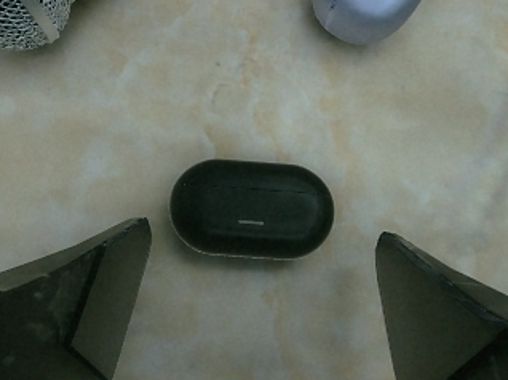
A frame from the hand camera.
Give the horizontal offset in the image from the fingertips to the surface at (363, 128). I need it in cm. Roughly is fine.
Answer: 5 centimetres right or so.
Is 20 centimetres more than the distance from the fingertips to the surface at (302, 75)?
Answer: Yes.
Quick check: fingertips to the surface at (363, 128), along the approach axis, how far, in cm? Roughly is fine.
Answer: That'd be 6 centimetres.
